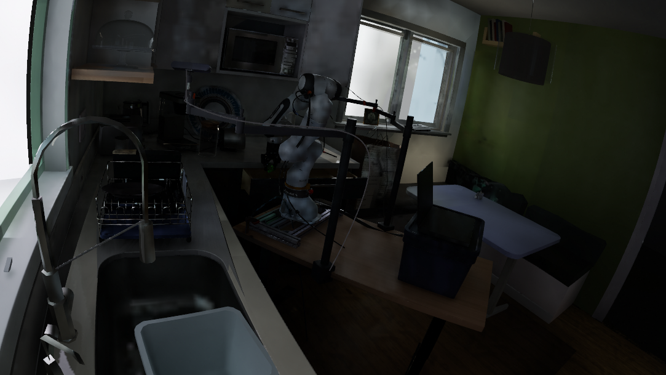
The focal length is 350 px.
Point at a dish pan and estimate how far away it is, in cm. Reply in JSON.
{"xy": [227, 372], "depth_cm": 87.2}
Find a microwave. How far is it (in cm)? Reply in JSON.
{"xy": [244, 44], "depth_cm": 212.9}
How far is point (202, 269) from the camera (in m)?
1.122
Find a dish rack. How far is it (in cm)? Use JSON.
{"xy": [165, 222], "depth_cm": 111.7}
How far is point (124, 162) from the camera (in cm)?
130.4
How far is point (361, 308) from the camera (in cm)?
230.1
